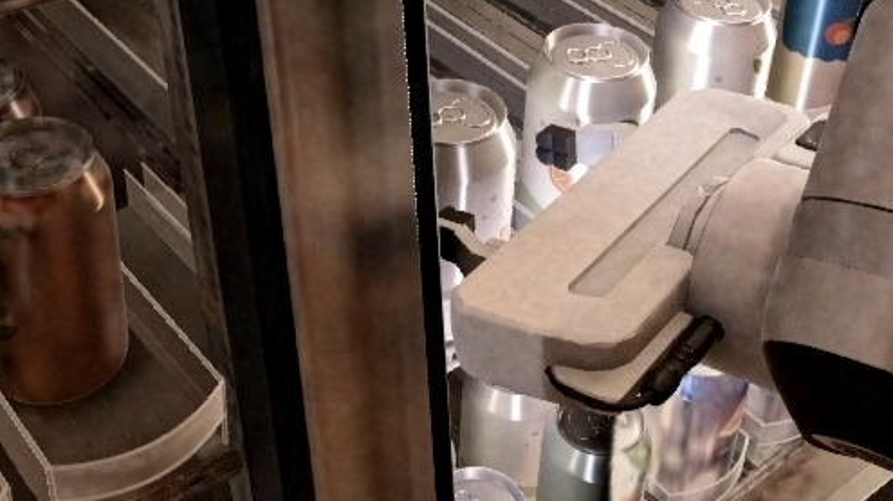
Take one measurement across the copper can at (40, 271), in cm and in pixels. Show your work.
Physical size ≈ 12.8 cm
Edges: (24, 117), (54, 403)
Size in pixels = √((54 - 24)² + (403 - 117)²) = 288 px
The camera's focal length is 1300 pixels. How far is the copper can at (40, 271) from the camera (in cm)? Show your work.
Depth = focal length · physical size / size in pixels = 1300 · 12.8 / 288 = 57.8 cm
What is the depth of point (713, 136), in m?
0.586
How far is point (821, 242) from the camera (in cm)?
38.8
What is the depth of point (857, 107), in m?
0.398
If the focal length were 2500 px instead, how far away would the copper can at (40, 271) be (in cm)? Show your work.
Depth = focal length · physical size / size in pixels = 2500 · 12.8 / 288 = 111.1 cm
